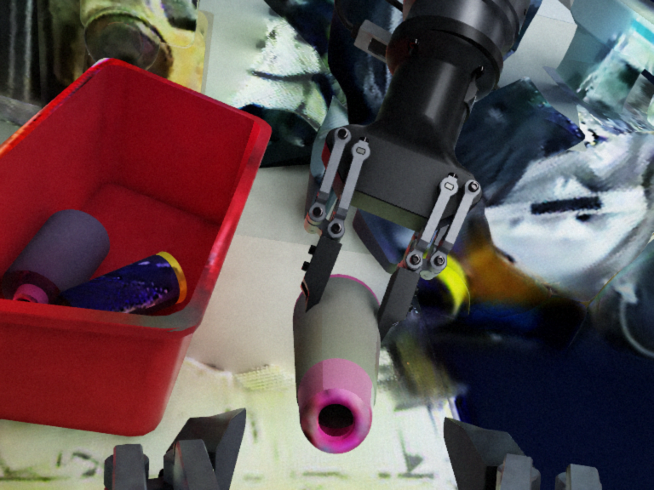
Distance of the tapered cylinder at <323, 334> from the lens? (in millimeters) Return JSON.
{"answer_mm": 298}
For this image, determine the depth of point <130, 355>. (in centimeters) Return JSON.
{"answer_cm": 46.9}
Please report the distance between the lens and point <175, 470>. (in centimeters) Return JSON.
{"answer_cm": 14.9}
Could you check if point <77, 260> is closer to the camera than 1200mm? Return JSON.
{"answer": true}
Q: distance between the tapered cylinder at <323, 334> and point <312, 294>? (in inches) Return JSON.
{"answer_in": 2.1}
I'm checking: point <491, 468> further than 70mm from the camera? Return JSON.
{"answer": true}
